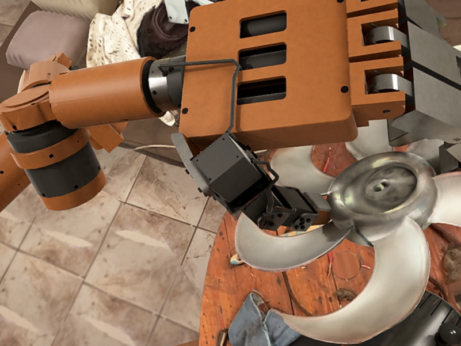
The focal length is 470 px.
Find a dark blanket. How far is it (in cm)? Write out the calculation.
Position in the image: (166, 32)
Edges: (145, 14), (172, 52)
Apparent size = √((172 − 145)² + (52 − 14)²) = 47 px
True size ≈ 14.5 cm
Depth = focal length × true size ÷ apparent size = 470 × 14.5 ÷ 47 = 145.0 cm
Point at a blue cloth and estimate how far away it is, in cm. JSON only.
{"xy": [246, 337], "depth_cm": 79.7}
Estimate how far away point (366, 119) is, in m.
0.311
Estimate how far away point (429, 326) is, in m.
0.470
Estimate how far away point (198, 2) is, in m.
1.378
